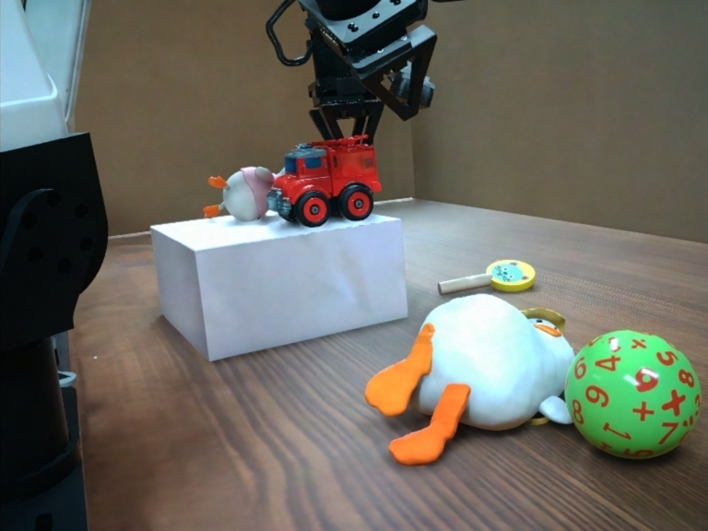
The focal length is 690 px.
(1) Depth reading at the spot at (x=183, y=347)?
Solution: Roughly 61.1 centimeters from the viewpoint.
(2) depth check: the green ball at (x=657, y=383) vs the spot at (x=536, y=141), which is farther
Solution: the spot at (x=536, y=141)
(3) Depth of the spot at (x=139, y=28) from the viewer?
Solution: 126.1 centimeters from the camera.
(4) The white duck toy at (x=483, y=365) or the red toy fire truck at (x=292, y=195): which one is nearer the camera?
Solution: The white duck toy is the nearer one.
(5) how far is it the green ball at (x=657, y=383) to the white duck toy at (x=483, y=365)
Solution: Around 8.7 centimeters, point to point.
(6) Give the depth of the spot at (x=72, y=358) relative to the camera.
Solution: It's roughly 60.4 centimeters from the lens.
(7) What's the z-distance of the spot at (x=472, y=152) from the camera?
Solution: The depth is 131.2 centimeters.
